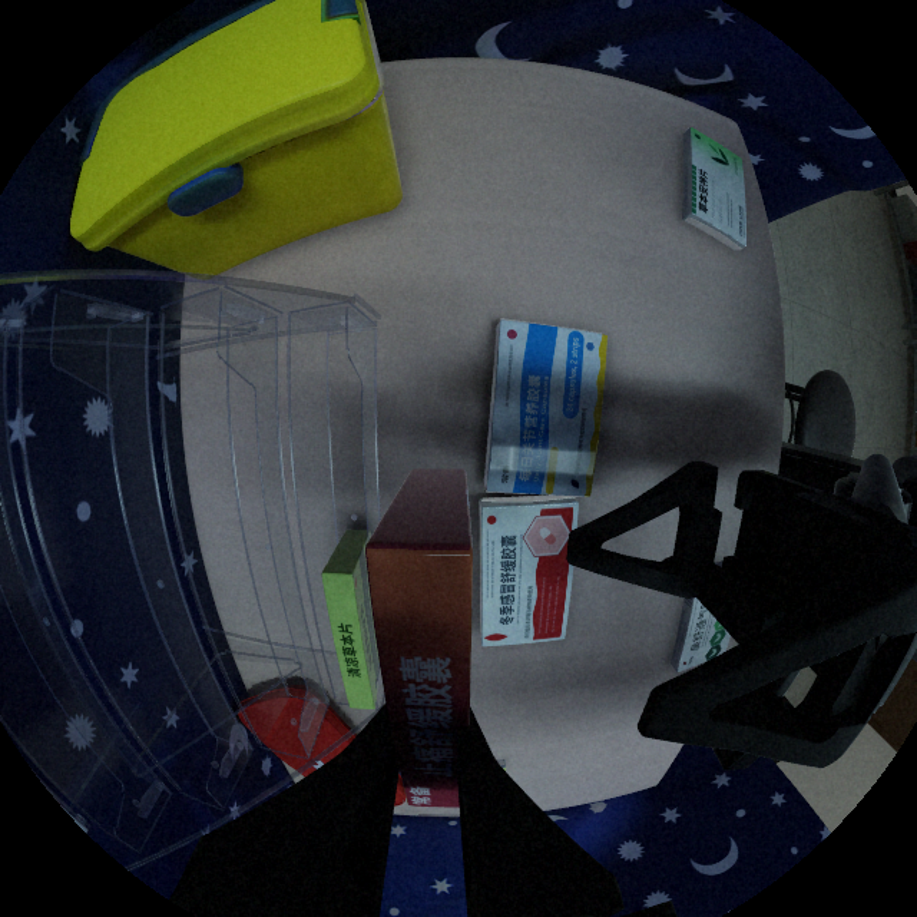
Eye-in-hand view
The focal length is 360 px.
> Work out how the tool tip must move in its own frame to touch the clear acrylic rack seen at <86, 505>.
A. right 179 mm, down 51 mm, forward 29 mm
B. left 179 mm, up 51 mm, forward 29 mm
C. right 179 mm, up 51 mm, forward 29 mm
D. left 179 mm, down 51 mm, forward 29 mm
B
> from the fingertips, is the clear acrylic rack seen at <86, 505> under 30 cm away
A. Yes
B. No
A
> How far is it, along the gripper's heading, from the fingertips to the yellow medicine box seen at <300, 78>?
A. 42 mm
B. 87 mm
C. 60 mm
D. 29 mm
A
